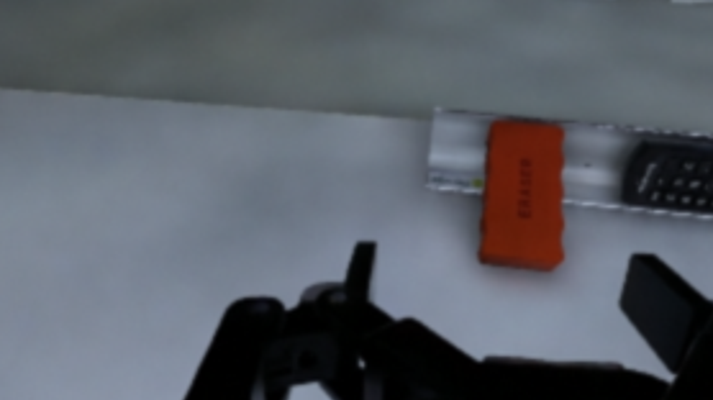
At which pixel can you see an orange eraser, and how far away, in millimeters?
[527,178], 326 millimeters

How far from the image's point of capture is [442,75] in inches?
21.53

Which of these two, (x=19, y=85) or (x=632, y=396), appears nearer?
(x=632, y=396)

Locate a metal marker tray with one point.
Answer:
(588, 170)

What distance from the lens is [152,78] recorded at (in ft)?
1.821

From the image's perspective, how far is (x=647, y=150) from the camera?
0.324 metres

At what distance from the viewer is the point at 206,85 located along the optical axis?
0.542 meters

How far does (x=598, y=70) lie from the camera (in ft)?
1.799

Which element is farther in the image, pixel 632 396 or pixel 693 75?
pixel 693 75

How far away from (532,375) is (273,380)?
62mm

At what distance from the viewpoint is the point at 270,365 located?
11.1 cm

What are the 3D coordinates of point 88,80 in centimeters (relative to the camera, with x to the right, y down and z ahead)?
(-30.1, -13.1, 55.4)

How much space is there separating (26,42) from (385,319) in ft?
2.286

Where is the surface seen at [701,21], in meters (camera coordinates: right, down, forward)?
(0.479, -0.243, 0.629)

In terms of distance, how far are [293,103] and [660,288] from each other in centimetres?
43.4

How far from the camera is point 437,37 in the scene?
0.611 m

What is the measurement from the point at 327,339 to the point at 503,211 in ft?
0.772

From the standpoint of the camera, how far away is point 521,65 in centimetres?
55.9
